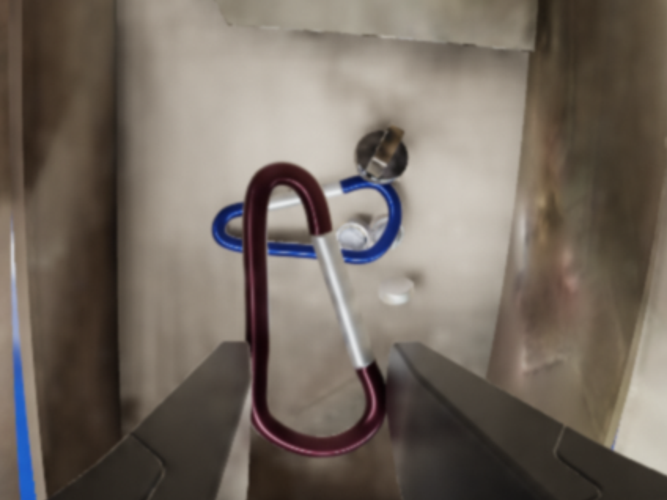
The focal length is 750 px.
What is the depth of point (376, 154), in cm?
16.1
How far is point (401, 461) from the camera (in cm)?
9.4
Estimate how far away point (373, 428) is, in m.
0.11
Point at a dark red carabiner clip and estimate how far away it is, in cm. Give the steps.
Location: (321, 445)
Edges: (245, 312), (358, 306)
Size in pixels = √((358 − 245)² + (312 − 306)²) = 113 px
Real size ≈ 1.6 cm
Depth = focal length × real size ÷ size in pixels = 750 × 1.6 ÷ 113 = 10.6 cm
